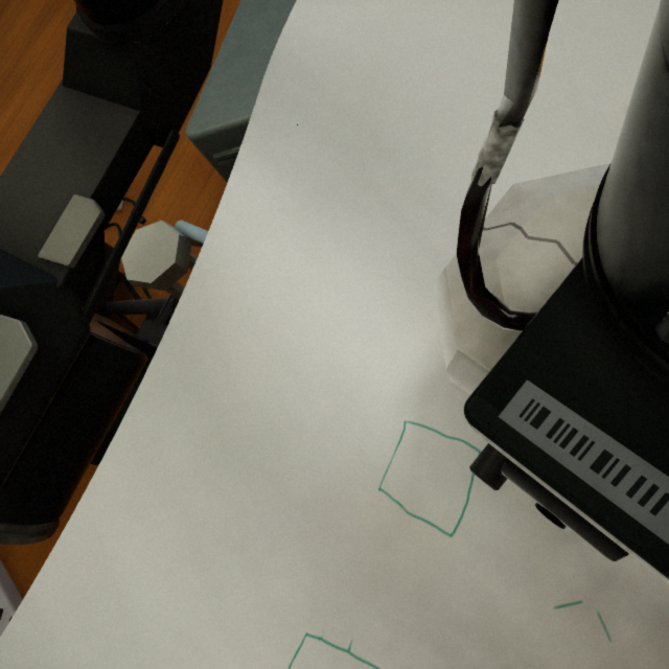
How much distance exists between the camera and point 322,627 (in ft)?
0.744

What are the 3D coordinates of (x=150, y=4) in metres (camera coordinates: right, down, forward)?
(-0.137, -0.244, 0.350)

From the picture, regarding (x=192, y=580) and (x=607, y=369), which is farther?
(x=192, y=580)

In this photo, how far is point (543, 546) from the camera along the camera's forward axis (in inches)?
8.24

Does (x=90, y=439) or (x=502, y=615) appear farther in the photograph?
(x=90, y=439)

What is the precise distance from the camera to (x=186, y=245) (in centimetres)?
64.1

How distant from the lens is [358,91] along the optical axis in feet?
1.045

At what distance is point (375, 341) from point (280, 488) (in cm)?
9.5

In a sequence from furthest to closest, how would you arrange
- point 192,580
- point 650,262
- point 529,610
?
point 192,580 > point 529,610 > point 650,262

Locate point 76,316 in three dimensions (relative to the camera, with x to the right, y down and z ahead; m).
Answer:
(-0.208, -0.015, 0.380)

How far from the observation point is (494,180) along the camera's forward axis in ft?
0.297

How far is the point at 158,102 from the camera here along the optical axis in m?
0.404

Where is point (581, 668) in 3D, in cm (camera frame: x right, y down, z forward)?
(10.1, 13.6, 19.3)

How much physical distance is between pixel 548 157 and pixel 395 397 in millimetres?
159

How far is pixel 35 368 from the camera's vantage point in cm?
36.8

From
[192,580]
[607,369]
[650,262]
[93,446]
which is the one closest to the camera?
[650,262]

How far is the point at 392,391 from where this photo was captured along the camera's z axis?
25.1 cm

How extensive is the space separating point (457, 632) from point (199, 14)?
0.493m

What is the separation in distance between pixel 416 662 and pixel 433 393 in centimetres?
12.1

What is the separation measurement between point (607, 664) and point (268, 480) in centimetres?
16.9

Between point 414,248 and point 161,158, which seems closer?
point 414,248

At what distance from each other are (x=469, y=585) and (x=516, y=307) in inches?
5.88

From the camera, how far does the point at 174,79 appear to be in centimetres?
41.1
